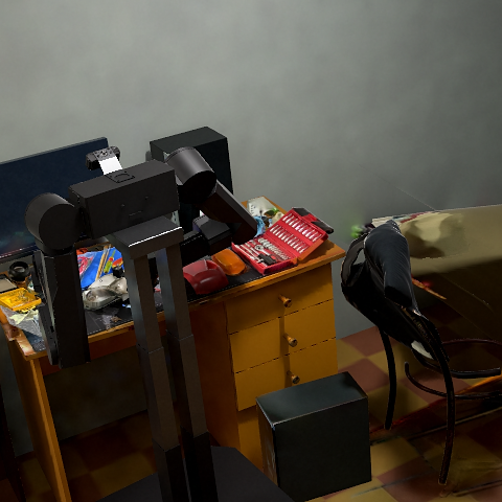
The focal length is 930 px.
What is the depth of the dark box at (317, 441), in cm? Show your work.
True span ≈ 40.1 cm
Edges: (301, 383), (332, 493)
Span in the image = √((332 - 301)² + (493 - 383)²) = 114 px
Distance = focal length × true span / span in the image = 930 × 40.1 / 114 = 327.1 cm
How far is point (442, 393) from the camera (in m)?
3.11
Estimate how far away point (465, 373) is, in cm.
305.2
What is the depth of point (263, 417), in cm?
313.8
